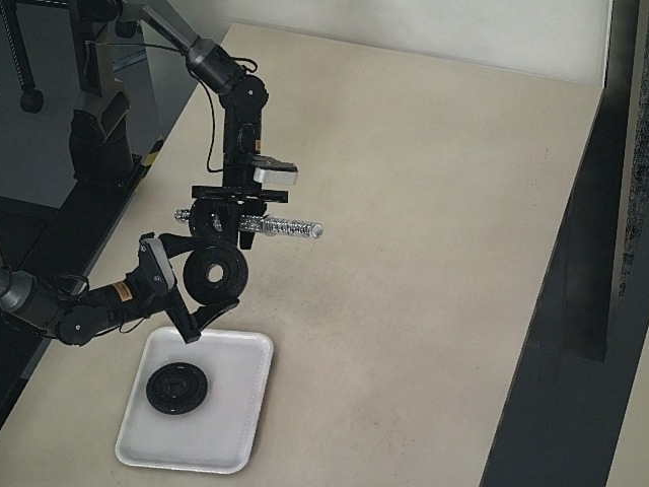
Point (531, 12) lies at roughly 2.7 m from the camera.
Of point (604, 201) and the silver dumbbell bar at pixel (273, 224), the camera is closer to the silver dumbbell bar at pixel (273, 224).
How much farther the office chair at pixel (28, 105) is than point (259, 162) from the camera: 1.6 m.
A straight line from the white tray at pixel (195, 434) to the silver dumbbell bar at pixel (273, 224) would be 0.3 m long.
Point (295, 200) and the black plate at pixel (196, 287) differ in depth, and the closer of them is the black plate at pixel (196, 287).
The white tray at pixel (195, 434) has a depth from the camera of 2.3 m.
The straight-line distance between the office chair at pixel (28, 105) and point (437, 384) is 1.9 m.
